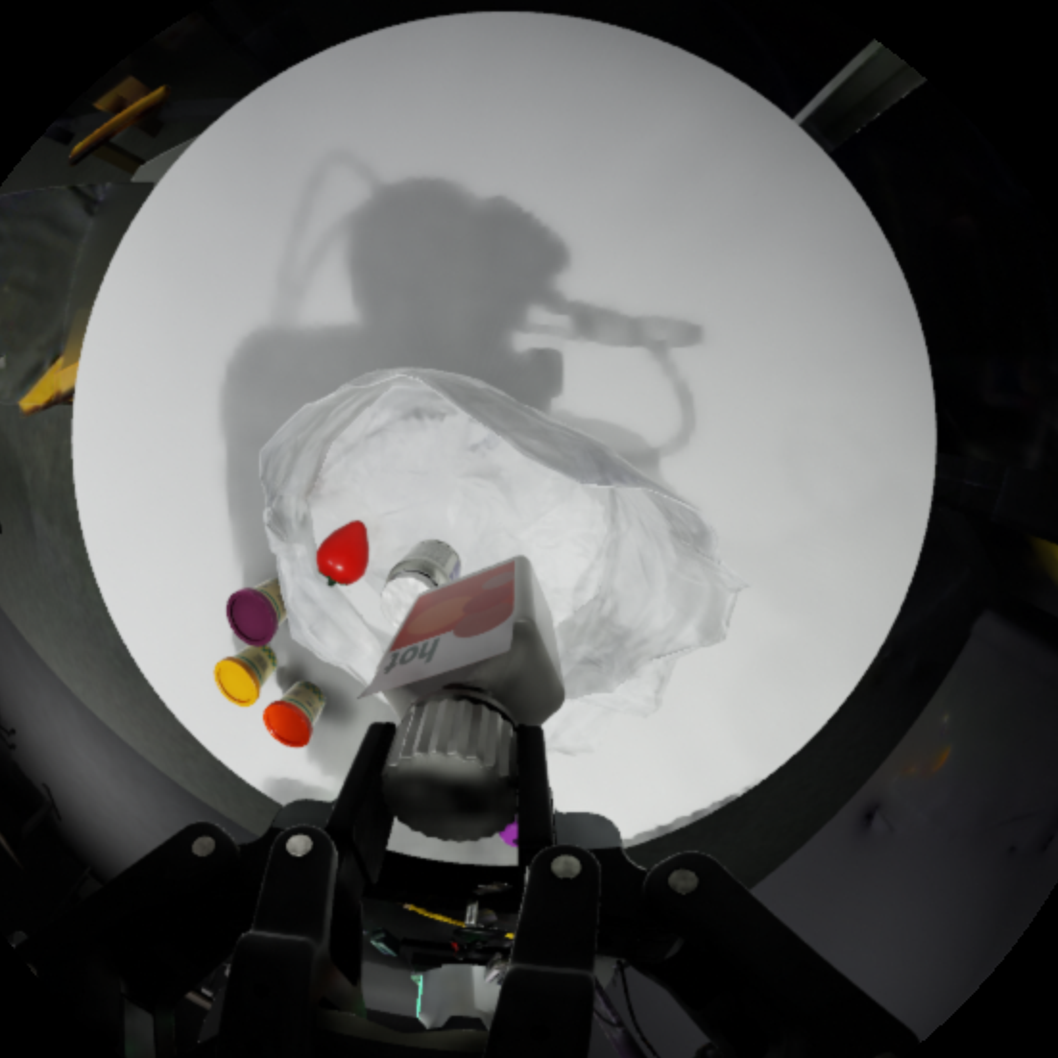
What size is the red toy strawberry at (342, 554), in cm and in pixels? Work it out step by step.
Physical size ~ 4.5 cm
Opposite edges: (342, 526), (342, 585)
Size in the image = 585 - 526 = 59 px
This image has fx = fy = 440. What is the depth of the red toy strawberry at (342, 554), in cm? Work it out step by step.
Distance from the camera = focal length * physical size / size in the image = 440 * 4.5 / 59 = 33.6 cm
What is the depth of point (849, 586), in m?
0.349
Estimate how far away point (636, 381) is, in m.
0.309
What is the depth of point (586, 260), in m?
0.282
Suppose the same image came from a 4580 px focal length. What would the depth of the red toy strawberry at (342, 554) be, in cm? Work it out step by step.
Distance from the camera = focal length * physical size / size in the image = 4580 * 4.5 / 59 = 349.3 cm
